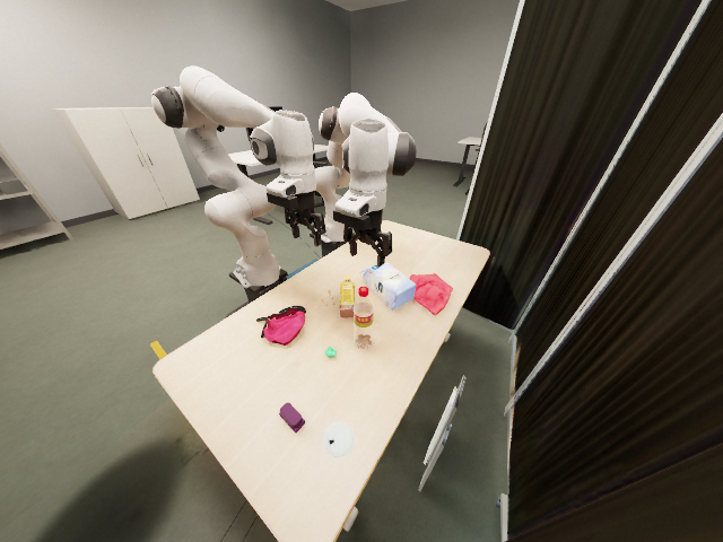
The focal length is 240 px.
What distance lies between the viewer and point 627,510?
5.9cm

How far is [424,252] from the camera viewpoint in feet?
4.24

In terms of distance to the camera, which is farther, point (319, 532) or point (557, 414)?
point (557, 414)

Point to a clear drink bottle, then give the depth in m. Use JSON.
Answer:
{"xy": [365, 338], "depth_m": 0.749}

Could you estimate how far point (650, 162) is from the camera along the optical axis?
0.67m

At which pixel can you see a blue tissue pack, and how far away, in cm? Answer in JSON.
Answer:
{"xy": [384, 285], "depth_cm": 95.5}

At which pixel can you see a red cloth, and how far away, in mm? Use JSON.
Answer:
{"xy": [435, 296], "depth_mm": 963}

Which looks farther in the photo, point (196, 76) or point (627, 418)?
point (196, 76)

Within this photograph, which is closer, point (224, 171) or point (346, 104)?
point (346, 104)

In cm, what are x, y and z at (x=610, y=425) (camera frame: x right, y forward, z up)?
(51.7, 49.9, -32.0)

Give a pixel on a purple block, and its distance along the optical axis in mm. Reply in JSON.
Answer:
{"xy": [298, 422], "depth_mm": 582}

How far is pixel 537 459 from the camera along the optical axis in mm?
742

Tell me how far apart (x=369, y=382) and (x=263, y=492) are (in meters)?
0.33

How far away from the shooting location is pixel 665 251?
50.8 cm

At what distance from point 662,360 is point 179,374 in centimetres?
112.7

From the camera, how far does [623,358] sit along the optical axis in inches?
20.75

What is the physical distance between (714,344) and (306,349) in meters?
0.83

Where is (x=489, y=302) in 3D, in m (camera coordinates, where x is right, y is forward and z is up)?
(0.800, 1.499, -0.194)

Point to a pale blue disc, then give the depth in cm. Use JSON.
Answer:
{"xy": [342, 435], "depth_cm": 58.4}

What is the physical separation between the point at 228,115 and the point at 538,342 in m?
1.40

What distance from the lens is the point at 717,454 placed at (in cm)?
7.8

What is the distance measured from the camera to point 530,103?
98.5cm
